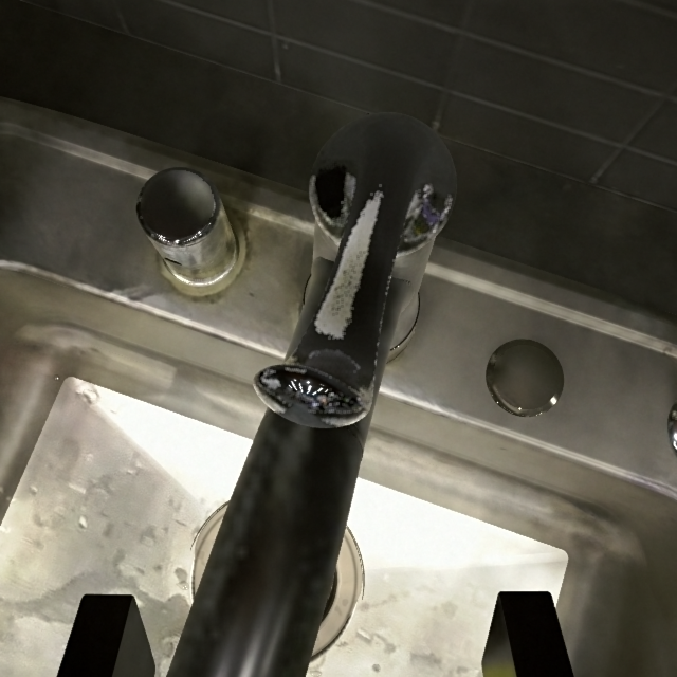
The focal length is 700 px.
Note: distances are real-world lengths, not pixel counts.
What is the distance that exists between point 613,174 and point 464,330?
0.122 metres

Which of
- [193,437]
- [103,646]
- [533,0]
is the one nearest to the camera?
[103,646]

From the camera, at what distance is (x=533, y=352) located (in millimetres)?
391

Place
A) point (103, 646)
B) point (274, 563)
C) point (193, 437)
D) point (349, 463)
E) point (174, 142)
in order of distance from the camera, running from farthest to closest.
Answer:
point (193, 437), point (174, 142), point (349, 463), point (274, 563), point (103, 646)

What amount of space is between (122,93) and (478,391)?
276 millimetres

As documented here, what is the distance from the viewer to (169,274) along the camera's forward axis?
1.311 feet

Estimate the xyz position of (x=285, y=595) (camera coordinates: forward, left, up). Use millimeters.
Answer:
(175, 13, -64)

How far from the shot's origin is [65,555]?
0.490 meters

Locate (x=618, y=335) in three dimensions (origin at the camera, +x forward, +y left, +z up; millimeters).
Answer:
(396, -157, 1)

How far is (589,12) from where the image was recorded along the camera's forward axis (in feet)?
0.956

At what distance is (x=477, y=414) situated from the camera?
1.266 feet

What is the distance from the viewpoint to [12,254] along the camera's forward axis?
40.1 cm

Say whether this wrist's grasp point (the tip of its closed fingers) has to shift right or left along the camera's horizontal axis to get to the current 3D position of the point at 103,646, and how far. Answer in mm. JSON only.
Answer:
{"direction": "left", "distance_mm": 28}

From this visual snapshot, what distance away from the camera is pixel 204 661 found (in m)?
0.169

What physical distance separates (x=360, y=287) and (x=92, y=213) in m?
0.281

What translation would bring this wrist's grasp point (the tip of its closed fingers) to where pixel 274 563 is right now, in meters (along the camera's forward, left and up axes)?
(0.068, 0.013, -0.015)

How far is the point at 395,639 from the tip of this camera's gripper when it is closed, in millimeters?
415

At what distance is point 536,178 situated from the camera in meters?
0.418

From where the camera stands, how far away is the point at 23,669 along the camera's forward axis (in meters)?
0.474

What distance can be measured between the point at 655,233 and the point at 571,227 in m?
0.049

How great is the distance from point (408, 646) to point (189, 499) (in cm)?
18.4

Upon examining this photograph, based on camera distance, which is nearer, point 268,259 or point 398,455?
point 268,259

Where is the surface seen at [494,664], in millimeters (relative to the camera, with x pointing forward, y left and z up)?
(102, -23, -47)

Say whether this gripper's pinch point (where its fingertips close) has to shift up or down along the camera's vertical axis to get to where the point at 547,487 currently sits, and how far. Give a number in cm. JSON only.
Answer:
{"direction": "down", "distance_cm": 5.8}

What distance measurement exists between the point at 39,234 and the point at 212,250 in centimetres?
11.7

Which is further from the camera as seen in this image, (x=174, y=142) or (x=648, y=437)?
(x=174, y=142)
